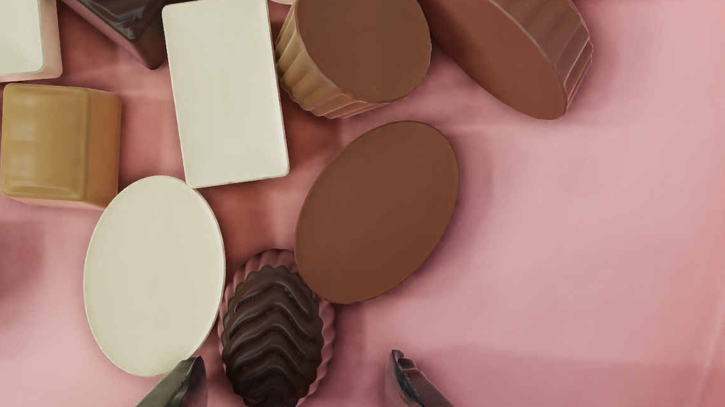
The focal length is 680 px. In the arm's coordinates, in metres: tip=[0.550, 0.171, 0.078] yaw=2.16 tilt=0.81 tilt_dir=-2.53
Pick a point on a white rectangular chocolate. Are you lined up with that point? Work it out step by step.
White rectangular chocolate: at (224, 36)
Going straight down, the gripper lands at: (305, 331)
Error right in the image: about -0.014 m
Error up in the image: about 0.062 m
Image right, in the arm's axes = (cos(yaw), sin(yaw)) = (cos(2.16), sin(2.16)) = (-0.556, 0.831)
Image up, in the arm's axes = (-sin(yaw), cos(yaw)) = (-0.831, -0.556)
Move = error right * image right + error up * image up = -0.014 * (-0.556, 0.831) + 0.062 * (-0.831, -0.556) = (-0.044, -0.046) m
New position = tip + move = (0.550, 0.171) + (-0.044, -0.046) = (0.506, 0.125) m
Distance to move = sqrt((-0.044)^2 + (-0.046)^2) = 0.064 m
Lined up (within 0.02 m)? 0.064 >= 0.02, so no
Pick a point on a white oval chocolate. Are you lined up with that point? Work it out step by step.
White oval chocolate: at (169, 280)
Going straight down, the gripper lands at: (305, 331)
Error right in the image: about -0.027 m
Error up in the image: about 0.013 m
Image right, in the arm's axes = (cos(yaw), sin(yaw)) = (cos(2.16), sin(2.16)) = (-0.556, 0.831)
Image up, in the arm's axes = (-sin(yaw), cos(yaw)) = (-0.831, -0.556)
Move = error right * image right + error up * image up = -0.027 * (-0.556, 0.831) + 0.013 * (-0.831, -0.556) = (0.004, -0.030) m
New position = tip + move = (0.550, 0.171) + (0.004, -0.030) = (0.554, 0.141) m
Distance to move = sqrt(0.004^2 + (-0.030)^2) = 0.030 m
Lined up (within 0.02 m)? 0.030 >= 0.02, so no
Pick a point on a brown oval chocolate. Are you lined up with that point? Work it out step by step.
Brown oval chocolate: at (533, 74)
Going straight down, the gripper lands at: (305, 331)
Error right in the image: about 0.047 m
Error up in the image: about 0.053 m
Image right, in the arm's axes = (cos(yaw), sin(yaw)) = (cos(2.16), sin(2.16)) = (-0.556, 0.831)
Image up, in the arm's axes = (-sin(yaw), cos(yaw)) = (-0.831, -0.556)
Move = error right * image right + error up * image up = 0.047 * (-0.556, 0.831) + 0.053 * (-0.831, -0.556) = (-0.070, 0.010) m
New position = tip + move = (0.550, 0.171) + (-0.070, 0.010) = (0.480, 0.181) m
Distance to move = sqrt((-0.070)^2 + 0.010^2) = 0.071 m
Lined up (within 0.02 m)? 0.071 >= 0.02, so no
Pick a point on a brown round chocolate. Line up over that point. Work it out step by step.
Brown round chocolate: at (375, 24)
Going straight down, the gripper lands at: (305, 331)
Error right in the image: about 0.016 m
Error up in the image: about 0.062 m
Image right, in the arm's axes = (cos(yaw), sin(yaw)) = (cos(2.16), sin(2.16)) = (-0.556, 0.831)
Image up, in the arm's axes = (-sin(yaw), cos(yaw)) = (-0.831, -0.556)
Move = error right * image right + error up * image up = 0.016 * (-0.556, 0.831) + 0.062 * (-0.831, -0.556) = (-0.060, -0.021) m
New position = tip + move = (0.550, 0.171) + (-0.060, -0.021) = (0.490, 0.150) m
Distance to move = sqrt((-0.060)^2 + (-0.021)^2) = 0.064 m
Lined up before moving (within 0.02 m)? 0.064 >= 0.02, so no
